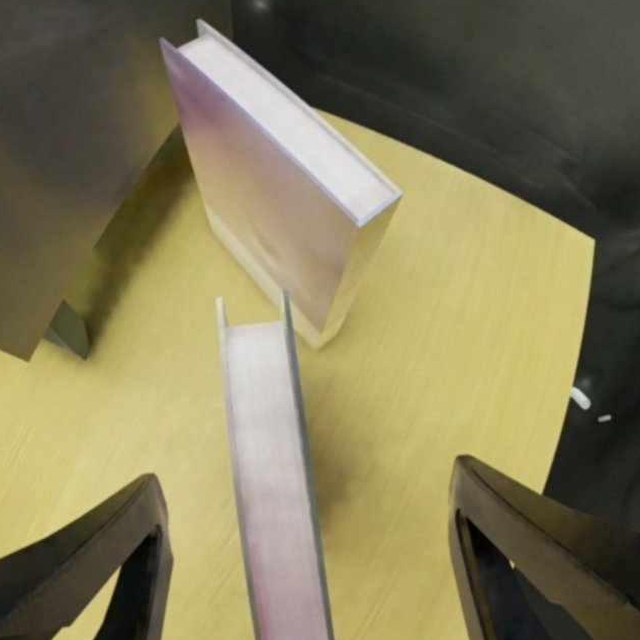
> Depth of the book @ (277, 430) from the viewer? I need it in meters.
0.151 meters.
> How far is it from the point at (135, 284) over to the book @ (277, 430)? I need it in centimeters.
30.3 centimeters.
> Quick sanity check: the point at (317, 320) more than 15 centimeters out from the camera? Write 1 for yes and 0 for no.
1
